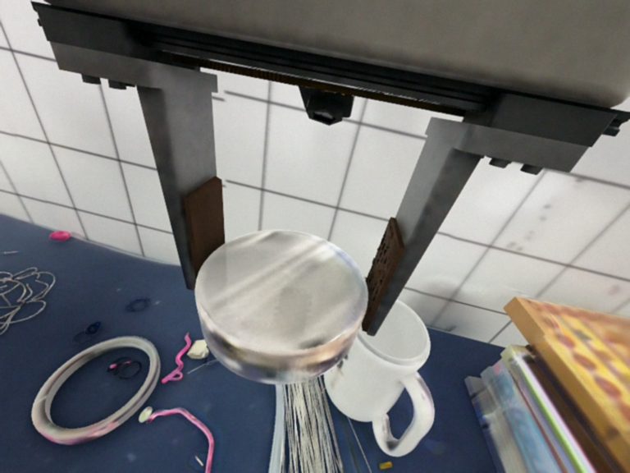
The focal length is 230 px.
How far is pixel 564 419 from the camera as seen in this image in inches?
7.81

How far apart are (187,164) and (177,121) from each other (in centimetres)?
1.5

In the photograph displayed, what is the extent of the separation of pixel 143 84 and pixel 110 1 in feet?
0.051

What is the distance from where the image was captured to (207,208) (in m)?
0.099

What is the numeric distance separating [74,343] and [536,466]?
476 mm

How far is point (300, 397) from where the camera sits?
9.65 inches

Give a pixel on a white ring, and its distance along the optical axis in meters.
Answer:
[43,416], 0.189 meters

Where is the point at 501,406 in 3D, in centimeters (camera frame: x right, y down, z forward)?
(21.0, 19.1, 25.5)

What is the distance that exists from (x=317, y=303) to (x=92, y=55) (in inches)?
4.00

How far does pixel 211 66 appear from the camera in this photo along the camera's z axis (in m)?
0.084

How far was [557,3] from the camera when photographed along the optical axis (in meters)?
0.039

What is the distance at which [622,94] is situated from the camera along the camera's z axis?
0.046 metres

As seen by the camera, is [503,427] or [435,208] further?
[503,427]

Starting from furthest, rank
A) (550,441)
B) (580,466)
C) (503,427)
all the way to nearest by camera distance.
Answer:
(503,427) > (550,441) > (580,466)

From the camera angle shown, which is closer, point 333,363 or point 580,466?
point 333,363

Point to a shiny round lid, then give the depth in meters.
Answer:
[297,317], 0.087 meters

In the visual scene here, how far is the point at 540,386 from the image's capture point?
0.722ft

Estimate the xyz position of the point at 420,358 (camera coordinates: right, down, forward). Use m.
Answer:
(0.084, 0.098, 0.182)

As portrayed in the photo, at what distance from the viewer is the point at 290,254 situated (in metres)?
0.119
